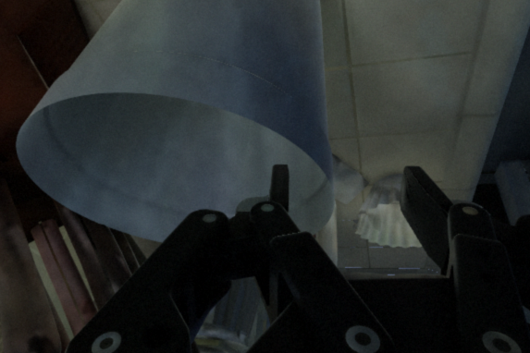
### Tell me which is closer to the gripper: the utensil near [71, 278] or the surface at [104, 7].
The utensil near [71, 278].

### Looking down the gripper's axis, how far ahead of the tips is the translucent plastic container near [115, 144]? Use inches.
2.3 inches.

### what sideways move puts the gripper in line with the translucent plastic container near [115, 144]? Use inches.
Left by 5.2 inches.

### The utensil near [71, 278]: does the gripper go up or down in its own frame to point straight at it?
Down.

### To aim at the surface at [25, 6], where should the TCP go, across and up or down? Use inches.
Left by 9.1 inches; up by 3.1 inches.

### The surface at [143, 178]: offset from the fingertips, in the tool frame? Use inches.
Left by 4.6 inches; down by 1.1 inches; forward by 2.3 inches.

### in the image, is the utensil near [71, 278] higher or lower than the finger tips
Lower.

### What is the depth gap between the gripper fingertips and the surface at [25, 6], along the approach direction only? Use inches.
5.5 inches.

